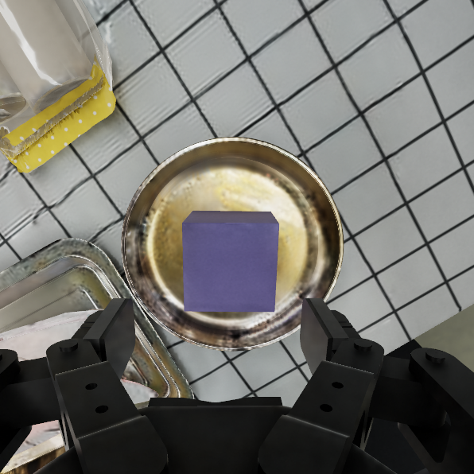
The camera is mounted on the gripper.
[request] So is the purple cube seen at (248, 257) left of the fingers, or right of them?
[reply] right
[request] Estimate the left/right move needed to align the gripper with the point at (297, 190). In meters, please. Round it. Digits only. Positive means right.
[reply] 0.05
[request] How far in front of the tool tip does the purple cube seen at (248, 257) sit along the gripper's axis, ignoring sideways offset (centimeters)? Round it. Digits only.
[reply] 6
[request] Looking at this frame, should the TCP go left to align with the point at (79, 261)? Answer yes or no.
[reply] Yes
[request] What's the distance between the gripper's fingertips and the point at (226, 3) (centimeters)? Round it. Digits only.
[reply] 24
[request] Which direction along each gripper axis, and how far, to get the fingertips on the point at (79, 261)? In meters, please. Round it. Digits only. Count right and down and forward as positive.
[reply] (-0.12, 0.02, 0.16)
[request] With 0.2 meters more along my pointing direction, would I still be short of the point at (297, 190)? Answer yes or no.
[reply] No
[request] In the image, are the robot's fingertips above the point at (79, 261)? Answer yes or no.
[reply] No
